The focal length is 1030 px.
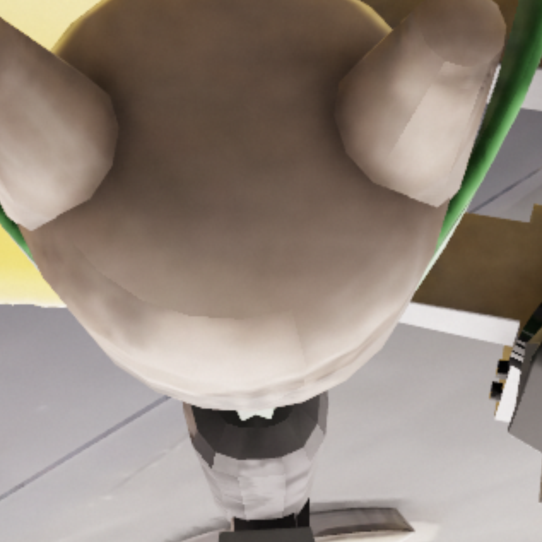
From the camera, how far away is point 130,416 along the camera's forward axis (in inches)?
57.65

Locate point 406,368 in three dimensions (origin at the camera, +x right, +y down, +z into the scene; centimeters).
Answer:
(17.2, 12.4, 132.1)

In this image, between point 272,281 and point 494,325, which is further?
point 494,325

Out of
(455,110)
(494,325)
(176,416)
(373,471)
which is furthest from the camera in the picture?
(373,471)

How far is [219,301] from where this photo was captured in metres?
0.08

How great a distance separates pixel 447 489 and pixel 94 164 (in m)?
1.97

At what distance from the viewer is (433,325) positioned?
0.20 meters

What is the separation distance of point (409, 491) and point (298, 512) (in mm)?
1832

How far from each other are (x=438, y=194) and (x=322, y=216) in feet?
0.03

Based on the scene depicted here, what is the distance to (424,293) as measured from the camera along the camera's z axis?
19.8 cm

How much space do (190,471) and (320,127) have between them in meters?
1.67

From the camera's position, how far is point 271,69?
0.269ft

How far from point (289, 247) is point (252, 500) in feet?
0.23

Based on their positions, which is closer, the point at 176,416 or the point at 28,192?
the point at 28,192

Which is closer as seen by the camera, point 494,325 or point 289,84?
point 289,84

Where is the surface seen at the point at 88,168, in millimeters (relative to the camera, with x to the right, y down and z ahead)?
(-14, -8, 79)

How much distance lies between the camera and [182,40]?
0.08 m

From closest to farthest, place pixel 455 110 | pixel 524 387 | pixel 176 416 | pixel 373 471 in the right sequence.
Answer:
pixel 455 110 → pixel 524 387 → pixel 176 416 → pixel 373 471

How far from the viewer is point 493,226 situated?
209mm

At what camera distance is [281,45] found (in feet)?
0.27

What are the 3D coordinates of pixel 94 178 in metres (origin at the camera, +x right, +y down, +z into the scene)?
(-0.014, -0.007, 0.080)

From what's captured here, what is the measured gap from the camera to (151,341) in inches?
3.22
